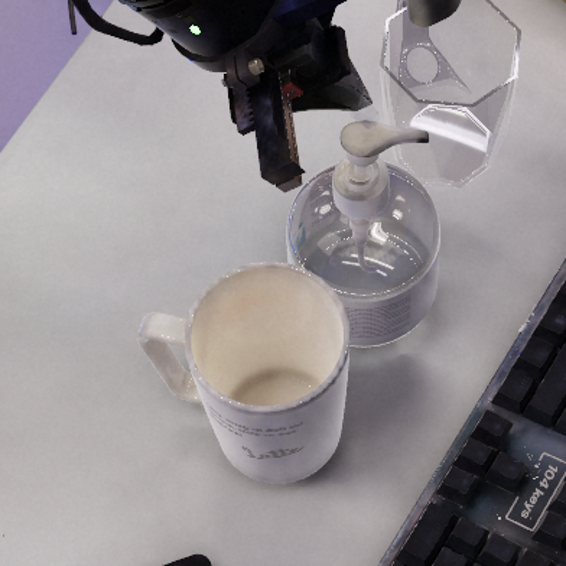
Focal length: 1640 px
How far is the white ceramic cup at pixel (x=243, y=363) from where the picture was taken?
~91.8 centimetres

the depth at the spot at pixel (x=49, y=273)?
~98.3 centimetres

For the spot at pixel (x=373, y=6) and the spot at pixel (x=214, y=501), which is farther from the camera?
the spot at pixel (x=373, y=6)

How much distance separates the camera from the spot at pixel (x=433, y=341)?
~94.9 centimetres

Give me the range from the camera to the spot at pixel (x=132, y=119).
~103.1 centimetres

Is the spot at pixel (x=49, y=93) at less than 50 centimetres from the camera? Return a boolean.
false

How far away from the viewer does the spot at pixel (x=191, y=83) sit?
~104.1 centimetres

